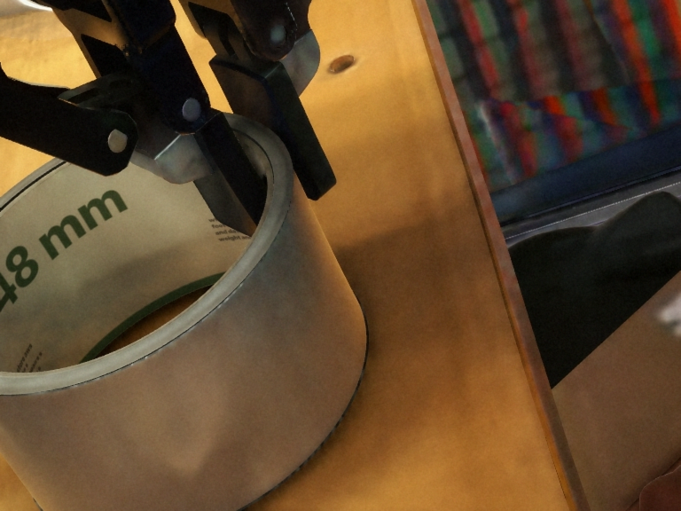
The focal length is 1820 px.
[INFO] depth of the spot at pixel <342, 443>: 40.7 centimeters
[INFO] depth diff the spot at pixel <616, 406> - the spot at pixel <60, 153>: 86.8 centimeters
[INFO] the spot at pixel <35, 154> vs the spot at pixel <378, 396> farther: the spot at pixel <35, 154>
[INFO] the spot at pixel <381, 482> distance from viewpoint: 39.3 centimeters
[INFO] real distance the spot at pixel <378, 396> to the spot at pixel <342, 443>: 1.5 centimeters
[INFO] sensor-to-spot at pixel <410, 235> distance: 45.3 centimeters
